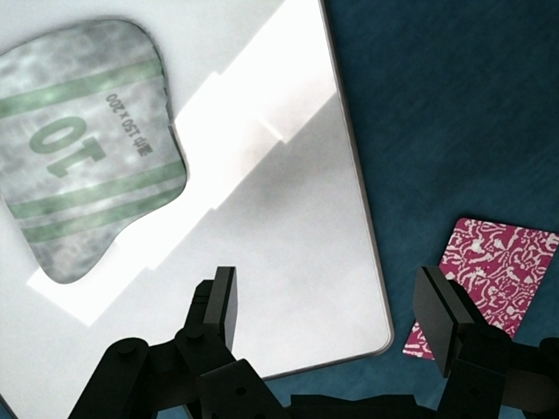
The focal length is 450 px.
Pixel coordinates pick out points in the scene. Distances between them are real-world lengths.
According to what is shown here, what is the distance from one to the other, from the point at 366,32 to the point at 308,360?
0.17 metres

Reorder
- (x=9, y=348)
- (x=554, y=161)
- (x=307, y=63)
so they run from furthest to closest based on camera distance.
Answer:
(x=9, y=348) → (x=554, y=161) → (x=307, y=63)

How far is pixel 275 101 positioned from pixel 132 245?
99 millimetres

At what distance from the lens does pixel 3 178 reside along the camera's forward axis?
19.3 centimetres

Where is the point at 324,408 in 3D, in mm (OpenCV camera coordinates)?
(11, 48, 109)

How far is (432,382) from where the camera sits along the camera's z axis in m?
0.26

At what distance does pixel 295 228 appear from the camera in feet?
0.72

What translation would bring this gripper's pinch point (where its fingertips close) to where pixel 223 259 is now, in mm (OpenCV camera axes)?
(-46, -5, 47)

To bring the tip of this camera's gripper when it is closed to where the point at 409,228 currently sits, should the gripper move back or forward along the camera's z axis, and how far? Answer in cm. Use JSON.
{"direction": "forward", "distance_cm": 4.5}

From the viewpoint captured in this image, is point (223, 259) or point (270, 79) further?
point (223, 259)

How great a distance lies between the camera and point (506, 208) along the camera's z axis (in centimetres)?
22.0

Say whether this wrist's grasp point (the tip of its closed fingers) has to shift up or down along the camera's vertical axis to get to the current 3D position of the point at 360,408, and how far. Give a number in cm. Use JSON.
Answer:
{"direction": "down", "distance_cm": 1.8}

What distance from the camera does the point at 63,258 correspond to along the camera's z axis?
0.675 feet

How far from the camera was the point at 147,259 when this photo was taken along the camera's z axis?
8.85 inches

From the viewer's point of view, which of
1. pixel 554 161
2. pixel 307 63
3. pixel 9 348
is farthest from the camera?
pixel 9 348

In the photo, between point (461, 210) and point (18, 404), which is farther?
point (18, 404)

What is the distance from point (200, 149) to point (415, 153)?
98 mm

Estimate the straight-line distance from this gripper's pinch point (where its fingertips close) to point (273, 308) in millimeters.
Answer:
67

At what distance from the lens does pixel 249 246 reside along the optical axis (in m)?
0.22

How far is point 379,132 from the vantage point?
204mm

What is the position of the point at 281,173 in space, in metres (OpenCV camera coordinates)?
(0.001, -0.016, 0.208)

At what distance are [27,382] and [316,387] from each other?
6.45 inches

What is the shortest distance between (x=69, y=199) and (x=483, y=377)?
171mm

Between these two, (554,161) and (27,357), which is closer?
(554,161)

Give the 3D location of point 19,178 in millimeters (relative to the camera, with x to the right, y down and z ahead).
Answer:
(-110, -13, 193)

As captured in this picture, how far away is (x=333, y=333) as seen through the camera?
0.24 meters

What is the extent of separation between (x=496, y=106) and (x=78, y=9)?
0.18 meters
